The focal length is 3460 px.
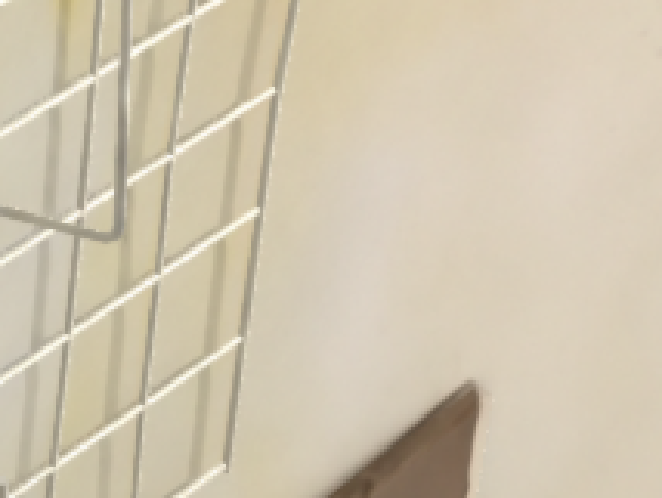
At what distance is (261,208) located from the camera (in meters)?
1.242

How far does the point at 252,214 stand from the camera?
1.238 m

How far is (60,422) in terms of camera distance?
1189mm

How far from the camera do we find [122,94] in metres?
0.941

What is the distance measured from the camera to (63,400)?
46.62 inches

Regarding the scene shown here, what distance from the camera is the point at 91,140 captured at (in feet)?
3.680

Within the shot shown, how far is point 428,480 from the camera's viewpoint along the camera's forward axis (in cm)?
148.6

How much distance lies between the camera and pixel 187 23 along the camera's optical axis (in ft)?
3.734

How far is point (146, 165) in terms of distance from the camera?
1163mm

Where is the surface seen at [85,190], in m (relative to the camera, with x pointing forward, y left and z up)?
(1.133, 0.081, 0.019)
